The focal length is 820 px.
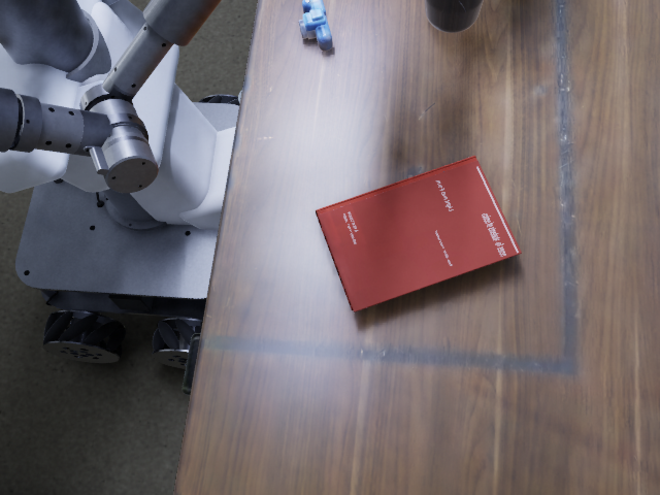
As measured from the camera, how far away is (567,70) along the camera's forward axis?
1231 millimetres

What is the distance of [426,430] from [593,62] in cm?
60.8

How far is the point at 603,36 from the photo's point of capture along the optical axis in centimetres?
124.9

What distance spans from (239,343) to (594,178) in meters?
0.55

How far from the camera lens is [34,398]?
2001mm

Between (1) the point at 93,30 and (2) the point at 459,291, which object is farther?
(1) the point at 93,30

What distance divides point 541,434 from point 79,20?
3.041 feet

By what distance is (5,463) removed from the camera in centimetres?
194.6

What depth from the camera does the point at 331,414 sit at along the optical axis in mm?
1061

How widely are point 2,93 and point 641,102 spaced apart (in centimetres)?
87.0

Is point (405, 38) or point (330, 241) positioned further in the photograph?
point (405, 38)

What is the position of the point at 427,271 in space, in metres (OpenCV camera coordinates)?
(0.129, 0.032, 1.087)

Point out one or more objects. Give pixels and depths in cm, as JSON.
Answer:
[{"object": "red book", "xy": [365, 240], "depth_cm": 111.0}]

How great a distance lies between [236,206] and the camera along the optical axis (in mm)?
1187

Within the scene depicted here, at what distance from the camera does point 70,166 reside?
147.9 centimetres

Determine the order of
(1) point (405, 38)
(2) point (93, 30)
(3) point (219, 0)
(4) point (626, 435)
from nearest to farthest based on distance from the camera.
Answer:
(3) point (219, 0), (4) point (626, 435), (1) point (405, 38), (2) point (93, 30)

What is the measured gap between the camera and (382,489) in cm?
102.1

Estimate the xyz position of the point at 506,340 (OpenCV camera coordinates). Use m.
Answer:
(0.232, 0.123, 1.080)
